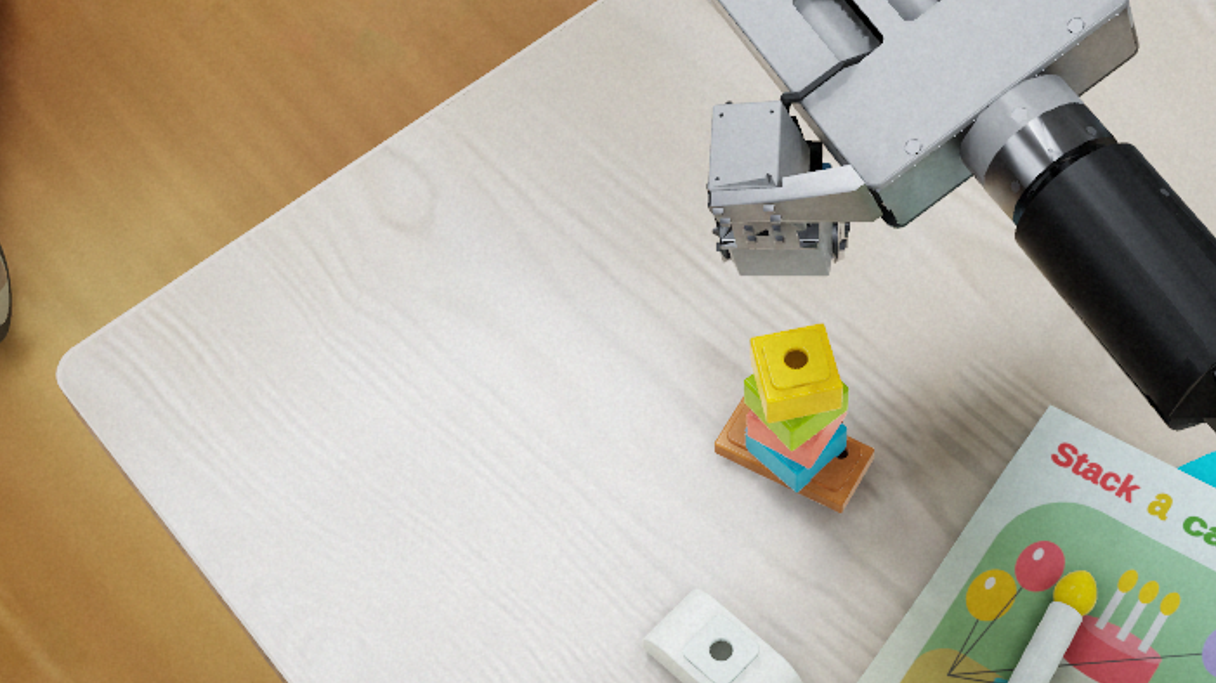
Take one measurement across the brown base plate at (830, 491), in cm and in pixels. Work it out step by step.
True span ≈ 3.3 cm
Edge pixels: (819, 504), (857, 440)
Apparent span = √((857 − 819)² + (504 − 440)²) = 74 px
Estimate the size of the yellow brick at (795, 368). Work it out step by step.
True span ≈ 3.6 cm
Edge pixels: (787, 329), (805, 415)
Apparent span = √((805 − 787)² + (415 − 329)²) = 88 px
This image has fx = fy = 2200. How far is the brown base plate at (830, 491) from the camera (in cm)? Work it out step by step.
Distance from the camera = focal length × true span / apparent span = 2200 × 3.3 / 74 = 98.1 cm
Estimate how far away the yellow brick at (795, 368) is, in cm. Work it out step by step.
Distance from the camera = focal length × true span / apparent span = 2200 × 3.6 / 88 = 90.0 cm
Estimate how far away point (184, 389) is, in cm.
102.1
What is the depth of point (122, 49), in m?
2.08
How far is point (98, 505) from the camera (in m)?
1.83
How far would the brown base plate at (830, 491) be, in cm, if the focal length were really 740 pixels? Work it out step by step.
Distance from the camera = focal length × true span / apparent span = 740 × 3.3 / 74 = 33.0 cm
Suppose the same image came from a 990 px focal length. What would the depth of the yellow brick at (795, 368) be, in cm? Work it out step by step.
Distance from the camera = focal length × true span / apparent span = 990 × 3.6 / 88 = 40.5 cm
